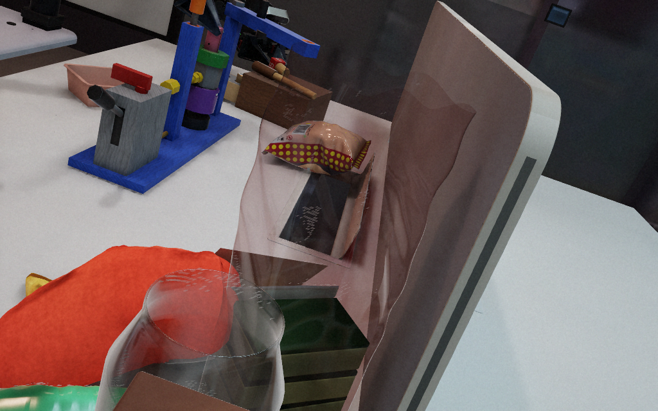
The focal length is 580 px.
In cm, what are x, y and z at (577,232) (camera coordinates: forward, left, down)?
(126.4, -54.2, 5.9)

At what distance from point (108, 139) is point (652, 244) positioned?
48.04 inches

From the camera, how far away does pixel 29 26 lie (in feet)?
4.372

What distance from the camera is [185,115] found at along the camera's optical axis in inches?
40.52

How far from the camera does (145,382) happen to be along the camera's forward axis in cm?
18.9

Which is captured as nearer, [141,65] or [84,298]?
[84,298]

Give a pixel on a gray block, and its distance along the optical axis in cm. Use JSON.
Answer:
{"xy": [145, 127], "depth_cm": 79.5}

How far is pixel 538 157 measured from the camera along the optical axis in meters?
0.304

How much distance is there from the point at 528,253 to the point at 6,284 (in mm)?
841

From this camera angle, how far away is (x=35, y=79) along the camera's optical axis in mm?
1047

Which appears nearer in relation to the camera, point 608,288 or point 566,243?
point 608,288

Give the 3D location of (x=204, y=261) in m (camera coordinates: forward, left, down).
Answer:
(0.431, 0.093, 0.042)

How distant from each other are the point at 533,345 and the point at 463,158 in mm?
432

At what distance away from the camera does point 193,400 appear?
0.620ft

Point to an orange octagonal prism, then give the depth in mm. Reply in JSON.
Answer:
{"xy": [194, 4], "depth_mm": 872}

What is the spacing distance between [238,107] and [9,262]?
764 millimetres

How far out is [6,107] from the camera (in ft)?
2.963

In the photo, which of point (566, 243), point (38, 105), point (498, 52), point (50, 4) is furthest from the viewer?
point (50, 4)

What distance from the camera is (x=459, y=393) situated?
62.3 centimetres
